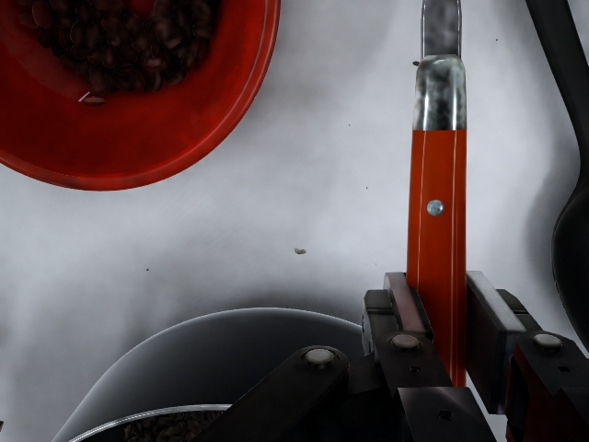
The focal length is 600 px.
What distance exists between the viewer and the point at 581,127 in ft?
0.829

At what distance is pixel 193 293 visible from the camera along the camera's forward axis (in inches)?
13.13

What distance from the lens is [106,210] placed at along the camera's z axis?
32.2 cm

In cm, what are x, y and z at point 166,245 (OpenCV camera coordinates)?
(-7.0, 1.3, 32.5)

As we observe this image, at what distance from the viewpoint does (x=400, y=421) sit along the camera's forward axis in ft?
0.319

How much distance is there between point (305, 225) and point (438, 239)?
0.555ft

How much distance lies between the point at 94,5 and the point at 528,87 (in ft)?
0.673

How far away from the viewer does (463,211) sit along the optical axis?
0.145m

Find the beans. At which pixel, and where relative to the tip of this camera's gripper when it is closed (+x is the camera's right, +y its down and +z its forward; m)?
(184,17), offset (-0.088, -0.116, 0.104)

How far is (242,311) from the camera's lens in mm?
303

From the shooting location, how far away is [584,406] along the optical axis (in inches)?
3.73

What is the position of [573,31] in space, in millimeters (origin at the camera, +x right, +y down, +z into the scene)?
(115, -78, 245)

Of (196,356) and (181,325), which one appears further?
(181,325)

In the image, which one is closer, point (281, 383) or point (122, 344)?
point (281, 383)

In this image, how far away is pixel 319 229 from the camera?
12.32 inches

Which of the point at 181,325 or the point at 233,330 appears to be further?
the point at 181,325

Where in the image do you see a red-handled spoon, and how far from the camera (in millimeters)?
(427, 251), 148 millimeters

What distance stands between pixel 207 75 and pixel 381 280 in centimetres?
13.9

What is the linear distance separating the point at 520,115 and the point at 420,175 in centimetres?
16.2
